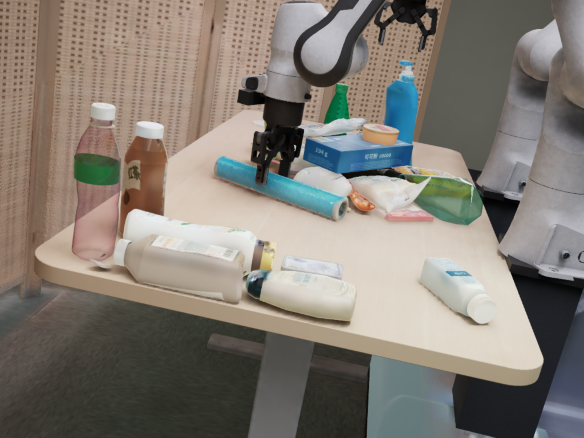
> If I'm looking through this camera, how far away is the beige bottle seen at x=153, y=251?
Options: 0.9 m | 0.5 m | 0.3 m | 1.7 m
0.9 m
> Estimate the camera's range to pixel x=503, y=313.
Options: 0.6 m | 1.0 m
1.0 m
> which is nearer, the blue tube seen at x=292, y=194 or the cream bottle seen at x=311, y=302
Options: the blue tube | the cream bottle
the cream bottle
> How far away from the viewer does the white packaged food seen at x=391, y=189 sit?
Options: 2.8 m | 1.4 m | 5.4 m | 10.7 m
1.4 m
